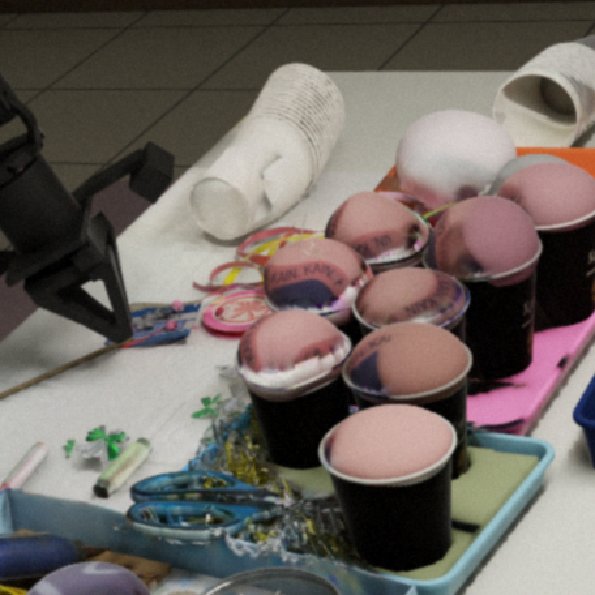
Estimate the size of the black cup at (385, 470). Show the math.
Real size ≈ 9.6 cm
Opposite edges: (381, 568), (389, 404)
Size in pixels = √((389 − 381)² + (568 − 404)²) = 164 px
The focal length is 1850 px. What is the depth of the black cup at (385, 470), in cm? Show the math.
Depth = focal length × real size ÷ size in pixels = 1850 × 9.6 ÷ 164 = 108.3 cm
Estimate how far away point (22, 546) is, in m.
1.13
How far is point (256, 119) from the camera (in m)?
1.61
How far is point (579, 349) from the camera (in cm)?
128.6
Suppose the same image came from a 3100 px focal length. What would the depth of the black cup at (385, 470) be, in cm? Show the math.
Depth = focal length × real size ÷ size in pixels = 3100 × 9.6 ÷ 164 = 181.5 cm
